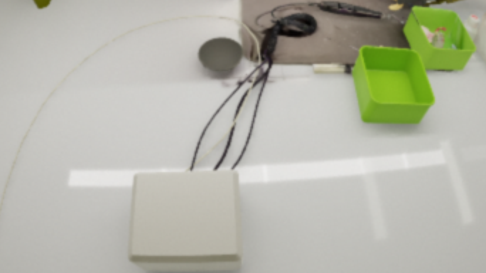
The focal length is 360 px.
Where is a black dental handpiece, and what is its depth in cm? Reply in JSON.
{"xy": [348, 10], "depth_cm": 76.8}
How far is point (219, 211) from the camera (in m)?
0.451
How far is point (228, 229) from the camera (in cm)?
43.6
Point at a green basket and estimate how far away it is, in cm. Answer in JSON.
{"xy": [408, 90], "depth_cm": 65.6}
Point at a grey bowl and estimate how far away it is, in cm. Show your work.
Pixel: (220, 47)
Edges: (197, 54), (242, 54)
Size in pixels = 242 - 197 = 45 px
Real size ≈ 9.0 cm
Distance = focal length × real size / size in pixels = 360 × 9.0 / 45 = 72.0 cm
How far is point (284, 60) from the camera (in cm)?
71.0
